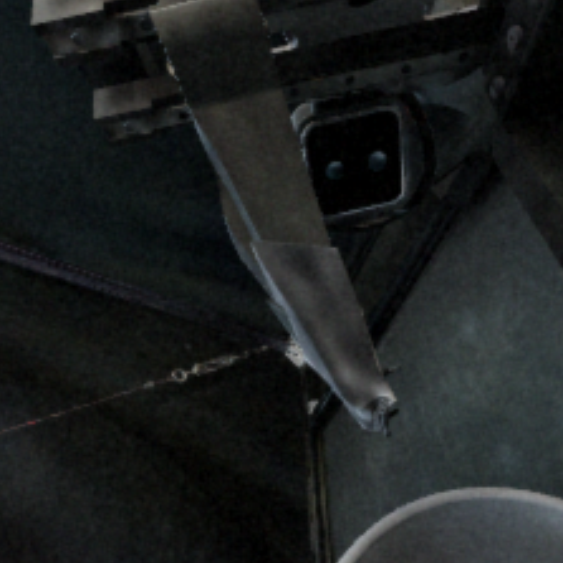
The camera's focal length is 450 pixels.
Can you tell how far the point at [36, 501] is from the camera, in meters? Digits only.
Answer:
0.408
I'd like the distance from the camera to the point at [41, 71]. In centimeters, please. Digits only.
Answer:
60.1
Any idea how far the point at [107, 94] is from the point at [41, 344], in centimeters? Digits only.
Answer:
53.4
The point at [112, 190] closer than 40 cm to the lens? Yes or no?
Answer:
No.
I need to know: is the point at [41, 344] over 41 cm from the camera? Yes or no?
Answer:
Yes.
